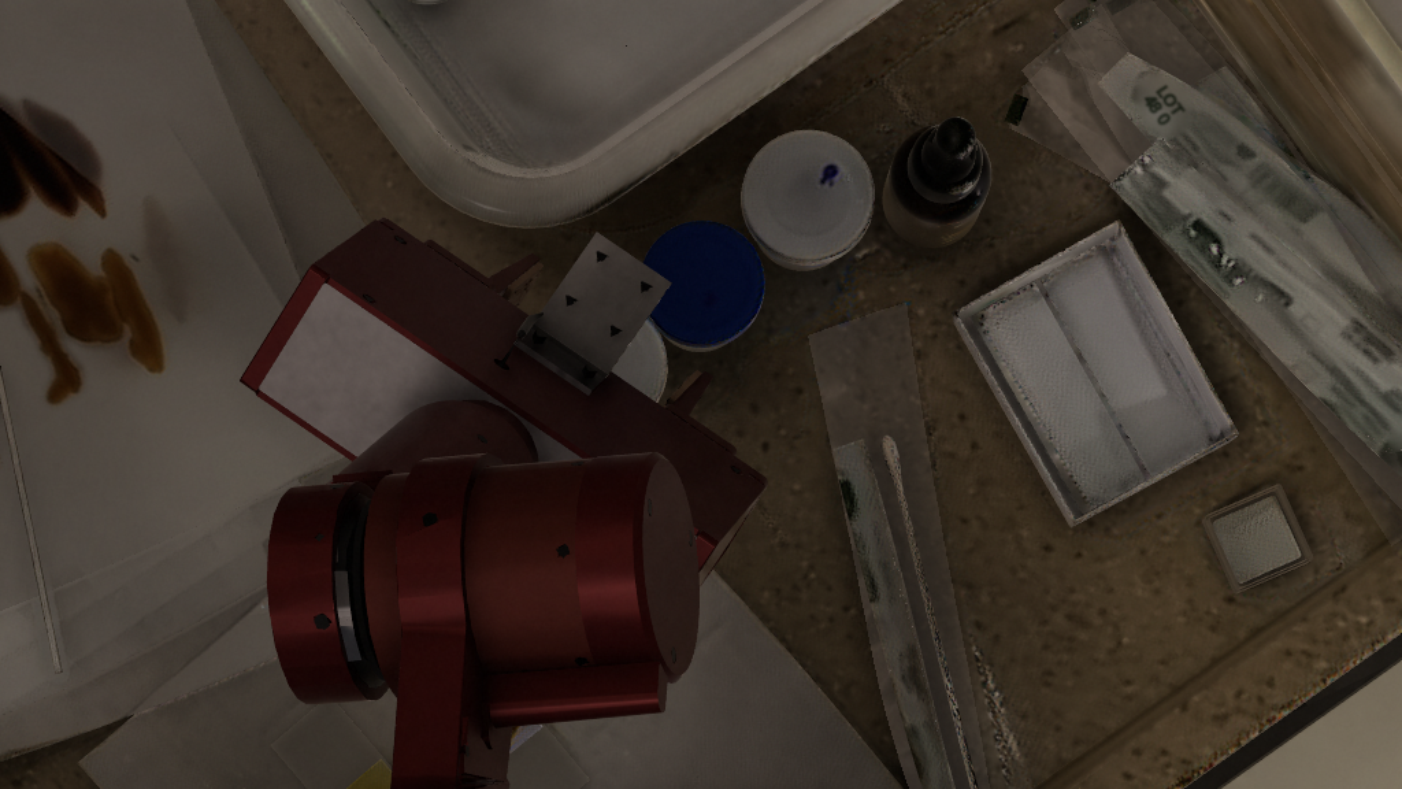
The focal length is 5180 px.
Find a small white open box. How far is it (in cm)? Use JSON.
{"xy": [1126, 371], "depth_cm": 169.8}
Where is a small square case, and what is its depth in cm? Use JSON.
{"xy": [1250, 552], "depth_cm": 168.7}
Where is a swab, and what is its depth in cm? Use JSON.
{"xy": [896, 470], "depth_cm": 169.1}
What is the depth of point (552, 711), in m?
1.313
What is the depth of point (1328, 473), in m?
1.699
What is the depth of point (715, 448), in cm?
154.1
